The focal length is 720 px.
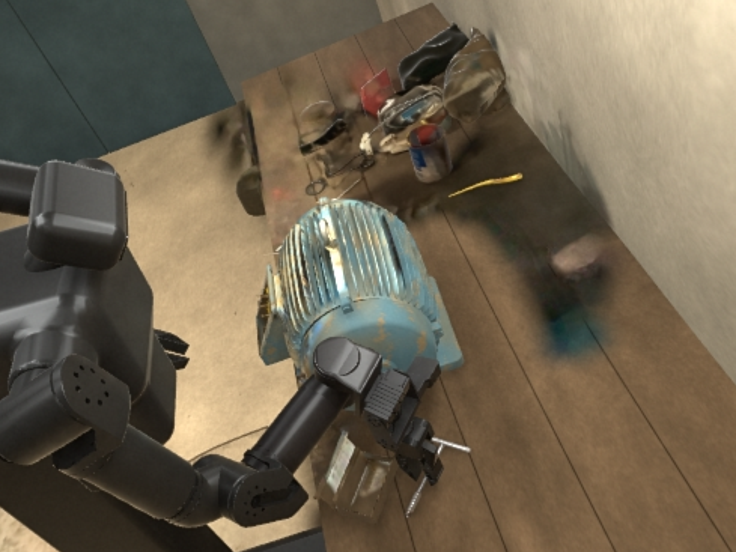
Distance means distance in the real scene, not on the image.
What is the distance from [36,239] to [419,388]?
65.3 cm

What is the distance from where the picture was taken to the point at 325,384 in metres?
1.130

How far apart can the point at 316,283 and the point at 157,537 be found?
1.853ft

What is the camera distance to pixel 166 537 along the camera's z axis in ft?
4.438

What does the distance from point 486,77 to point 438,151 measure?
259 mm

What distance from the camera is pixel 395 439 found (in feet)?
3.861

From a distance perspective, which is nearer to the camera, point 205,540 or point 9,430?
point 9,430

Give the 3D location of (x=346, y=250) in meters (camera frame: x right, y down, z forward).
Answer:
(-0.041, -0.049, 1.377)

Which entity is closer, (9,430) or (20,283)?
(9,430)

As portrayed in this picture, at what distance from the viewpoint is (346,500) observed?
1331mm

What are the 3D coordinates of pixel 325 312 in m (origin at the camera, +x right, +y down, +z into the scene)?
(-0.077, 0.066, 1.310)

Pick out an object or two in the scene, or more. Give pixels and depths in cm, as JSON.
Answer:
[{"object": "round beige cover", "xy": [316, 116], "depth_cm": 229.9}]

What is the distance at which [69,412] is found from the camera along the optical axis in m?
0.785

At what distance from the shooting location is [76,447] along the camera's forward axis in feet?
2.813

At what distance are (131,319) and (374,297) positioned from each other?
45.7cm

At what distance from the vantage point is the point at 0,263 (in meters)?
0.972

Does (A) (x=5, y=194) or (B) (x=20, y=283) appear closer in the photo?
(B) (x=20, y=283)

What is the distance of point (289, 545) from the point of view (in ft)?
6.632
